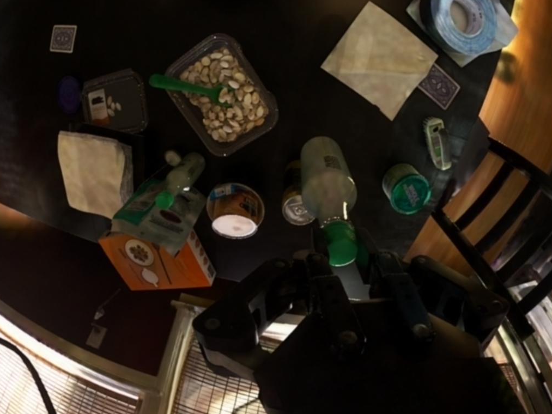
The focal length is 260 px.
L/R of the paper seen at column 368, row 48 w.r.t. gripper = Right.
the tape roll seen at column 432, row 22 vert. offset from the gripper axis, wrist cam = Up 268 millimetres.
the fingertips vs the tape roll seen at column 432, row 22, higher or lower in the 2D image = Lower.
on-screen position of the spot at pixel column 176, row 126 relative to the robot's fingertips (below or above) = Above.
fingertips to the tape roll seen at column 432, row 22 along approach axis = 252 millimetres.
